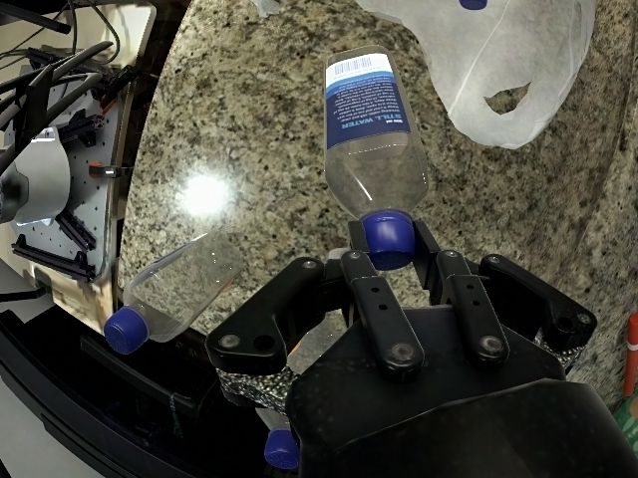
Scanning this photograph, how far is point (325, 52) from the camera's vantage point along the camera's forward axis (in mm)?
271

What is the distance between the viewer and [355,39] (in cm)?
26.3

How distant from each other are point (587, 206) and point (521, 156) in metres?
0.093

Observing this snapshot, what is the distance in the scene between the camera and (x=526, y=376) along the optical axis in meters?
0.064

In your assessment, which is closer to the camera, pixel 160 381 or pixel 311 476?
pixel 311 476

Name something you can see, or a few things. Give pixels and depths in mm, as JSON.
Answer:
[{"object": "clear bottle", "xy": [167, 278], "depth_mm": 219}]

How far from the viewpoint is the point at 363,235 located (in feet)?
0.478

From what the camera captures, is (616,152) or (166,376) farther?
(166,376)

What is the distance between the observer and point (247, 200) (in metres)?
0.324

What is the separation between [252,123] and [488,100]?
25.1 centimetres

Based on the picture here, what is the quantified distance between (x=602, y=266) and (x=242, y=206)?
36.2 cm

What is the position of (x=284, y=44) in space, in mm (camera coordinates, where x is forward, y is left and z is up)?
(273, 36, 204)

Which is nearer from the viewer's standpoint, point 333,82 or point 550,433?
point 550,433

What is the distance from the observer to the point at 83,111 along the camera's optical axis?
1.305 ft

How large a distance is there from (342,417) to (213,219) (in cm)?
30.8

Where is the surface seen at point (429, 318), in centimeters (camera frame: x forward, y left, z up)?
(9.1, -3.5, -2.5)

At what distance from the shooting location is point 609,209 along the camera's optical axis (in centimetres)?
16.9

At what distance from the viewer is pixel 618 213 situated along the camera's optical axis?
0.543ft
